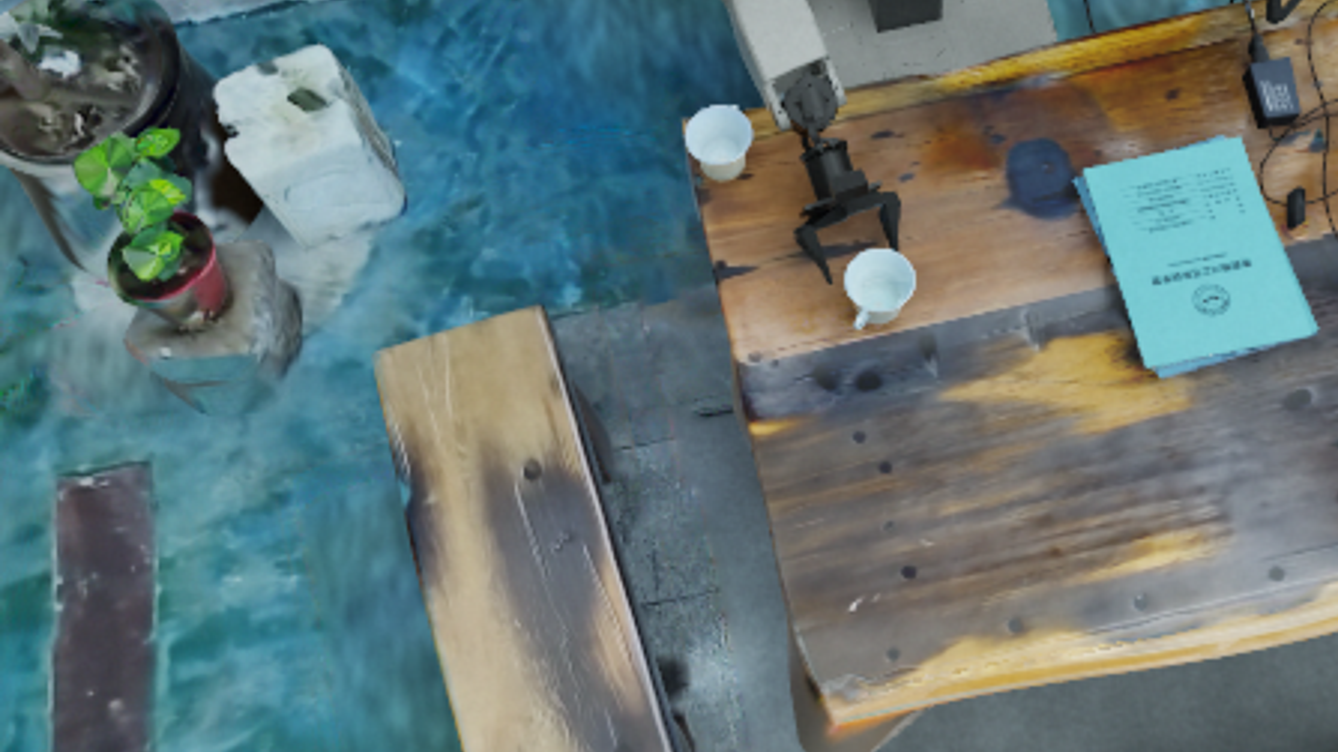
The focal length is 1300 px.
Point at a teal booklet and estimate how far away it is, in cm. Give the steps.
Location: (1162, 253)
Endpoints: (1116, 278), (1271, 228)
Span in pixels = √((1271 - 1116)² + (278 - 228)²) = 163 px
Real span ≈ 21.2 cm
Distance from the camera = focal length × real span / span in pixels = 1300 × 21.2 / 163 = 169.1 cm
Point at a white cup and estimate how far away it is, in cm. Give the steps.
Location: (893, 286)
Endpoints: (872, 249), (889, 320)
Span in pixels = √((889 - 872)² + (320 - 249)²) = 73 px
Real span ≈ 9.1 cm
Distance from the camera = focal length × real span / span in pixels = 1300 × 9.1 / 73 = 162.1 cm
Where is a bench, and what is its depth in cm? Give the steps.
Location: (603, 729)
Endpoints: (425, 609), (625, 556)
Span in pixels = √((625 - 425)² + (609 - 556)²) = 207 px
Real span ≈ 30.2 cm
Distance from the camera = focal length × real span / span in pixels = 1300 × 30.2 / 207 = 189.7 cm
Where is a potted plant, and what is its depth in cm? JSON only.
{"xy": [163, 265], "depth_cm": 203.0}
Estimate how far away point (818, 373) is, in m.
1.67
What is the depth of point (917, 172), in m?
1.75
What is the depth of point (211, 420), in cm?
245.6
